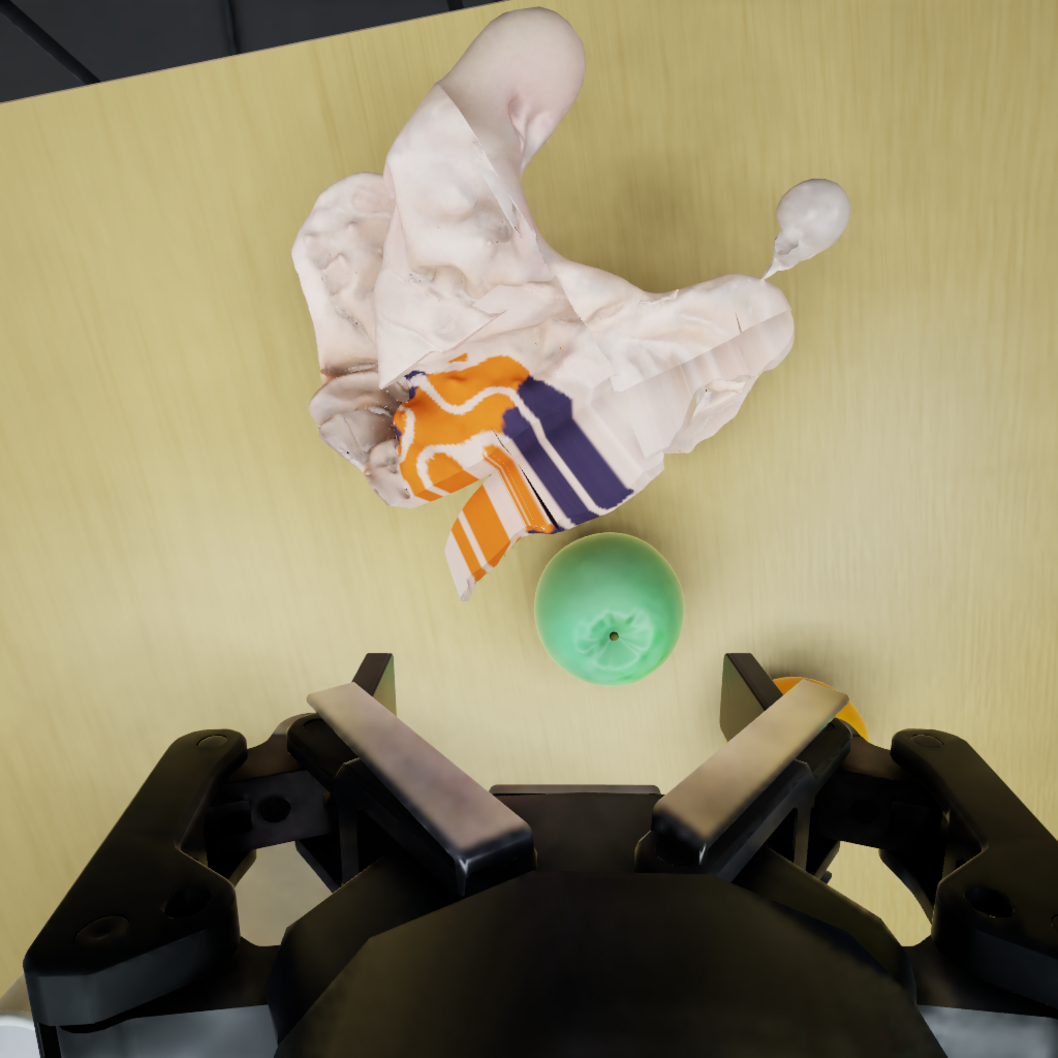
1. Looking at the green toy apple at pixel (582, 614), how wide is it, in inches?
3.0
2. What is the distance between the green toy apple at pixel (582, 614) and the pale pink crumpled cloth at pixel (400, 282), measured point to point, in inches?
6.7
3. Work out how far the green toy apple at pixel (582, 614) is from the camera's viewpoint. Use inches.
13.7
